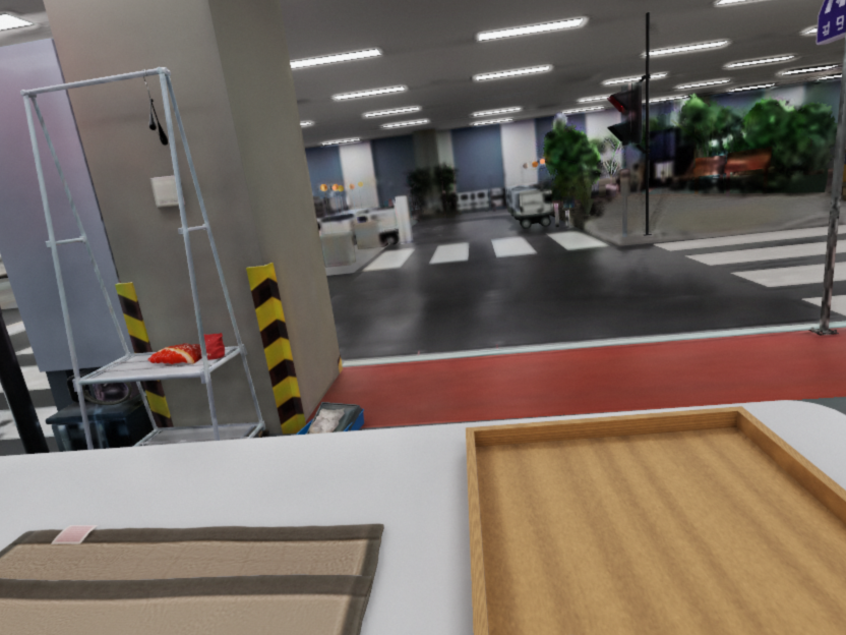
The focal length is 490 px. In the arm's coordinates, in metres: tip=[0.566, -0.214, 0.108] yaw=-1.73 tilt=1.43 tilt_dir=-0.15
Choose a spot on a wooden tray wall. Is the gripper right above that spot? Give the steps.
Wooden tray wall: at (697, 417)
Spot straight below the gripper: below the image
Error right in the image ~ 0.238 m
Error up in the image ~ 0.329 m
Image right, in the arm's axes = (cos(yaw), sin(yaw)) = (cos(-1.73), sin(-1.73)) = (-0.159, -0.987)
Image up, in the arm's axes = (-sin(yaw), cos(yaw)) = (0.987, -0.159)
Move = error right * image right + error up * image up = 0.238 * (-0.159, -0.987) + 0.329 * (0.987, -0.159) = (0.287, -0.287) m
Goal = tip + move = (0.566, -0.214) + (0.287, -0.287) = (0.853, -0.501) m
Length of the move = sqrt(0.287**2 + (-0.287)**2) = 0.406 m
Lined up (within 0.02 m)? 0.406 >= 0.02, so no
